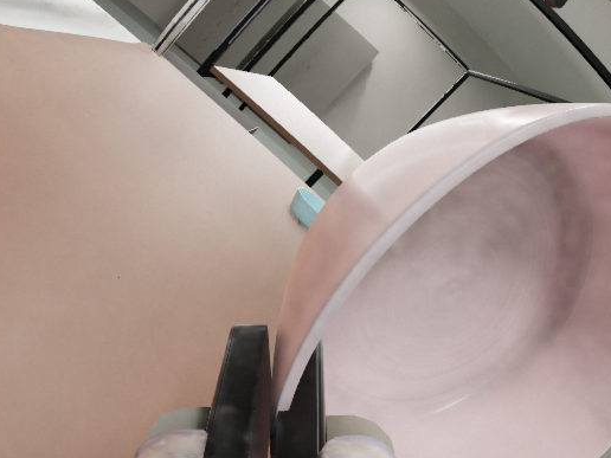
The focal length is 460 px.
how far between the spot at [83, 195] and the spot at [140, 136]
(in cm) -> They're about 27.5 centimeters apart.
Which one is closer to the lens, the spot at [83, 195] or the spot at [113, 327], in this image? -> The spot at [113, 327] is closer.
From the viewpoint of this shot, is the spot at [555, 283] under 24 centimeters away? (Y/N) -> Y
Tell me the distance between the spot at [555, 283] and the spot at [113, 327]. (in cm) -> About 35.3 centimeters, straight-line.
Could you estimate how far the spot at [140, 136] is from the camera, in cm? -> 73.5 centimeters.
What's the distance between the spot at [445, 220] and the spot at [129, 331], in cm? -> I get 34.7 centimeters.
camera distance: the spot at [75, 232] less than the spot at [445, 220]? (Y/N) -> N
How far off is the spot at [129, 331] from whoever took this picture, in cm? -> I'd estimate 38.7 centimeters.
